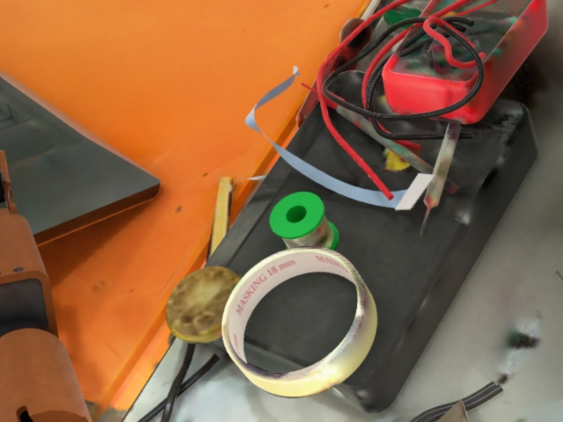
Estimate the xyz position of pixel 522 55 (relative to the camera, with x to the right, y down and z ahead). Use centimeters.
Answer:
(15.5, -10.0, 74.3)

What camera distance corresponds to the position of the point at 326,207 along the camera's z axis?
28.23 inches

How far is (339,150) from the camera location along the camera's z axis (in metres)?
0.743

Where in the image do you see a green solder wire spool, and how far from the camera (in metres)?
(288,221), 0.680 metres

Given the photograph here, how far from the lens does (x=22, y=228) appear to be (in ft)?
2.078

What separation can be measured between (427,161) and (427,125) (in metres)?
0.030

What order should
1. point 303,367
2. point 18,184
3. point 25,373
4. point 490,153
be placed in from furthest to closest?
point 18,184 > point 490,153 > point 303,367 > point 25,373

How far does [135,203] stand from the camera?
2.696 feet

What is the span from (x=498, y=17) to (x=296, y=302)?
0.236 metres

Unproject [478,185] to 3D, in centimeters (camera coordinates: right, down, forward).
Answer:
(11.7, -1.5, 68.5)

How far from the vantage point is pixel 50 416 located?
0.500 m

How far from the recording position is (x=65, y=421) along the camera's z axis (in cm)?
50.3

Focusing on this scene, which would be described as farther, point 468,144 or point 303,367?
point 468,144

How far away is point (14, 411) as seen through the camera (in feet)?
1.656

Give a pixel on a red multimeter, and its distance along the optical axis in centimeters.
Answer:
(462, 81), 69.7 centimeters

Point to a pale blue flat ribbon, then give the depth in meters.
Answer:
(416, 187), 0.673 meters

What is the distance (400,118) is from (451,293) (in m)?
0.108

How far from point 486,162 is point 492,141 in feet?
0.054

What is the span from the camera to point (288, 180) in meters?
0.743

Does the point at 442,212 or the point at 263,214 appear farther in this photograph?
the point at 263,214

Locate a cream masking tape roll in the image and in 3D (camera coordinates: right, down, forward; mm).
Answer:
[297,259], at (10, 29, 680)
